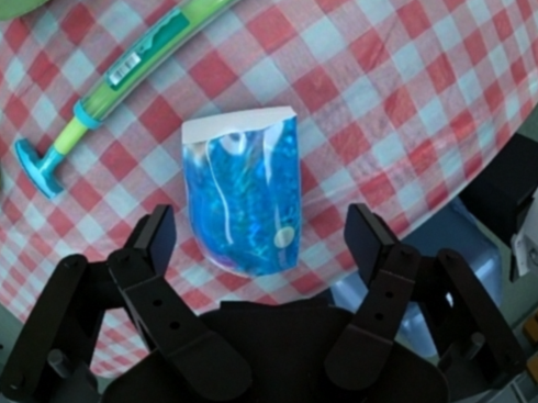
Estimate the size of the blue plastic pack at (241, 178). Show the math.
Real size ≈ 13.7 cm
Opposite edges: (238, 111), (247, 277)
Size in the image = √((247 − 238)² + (277 − 111)²) = 166 px
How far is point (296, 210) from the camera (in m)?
0.20
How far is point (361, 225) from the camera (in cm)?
11.4
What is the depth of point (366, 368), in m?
0.04
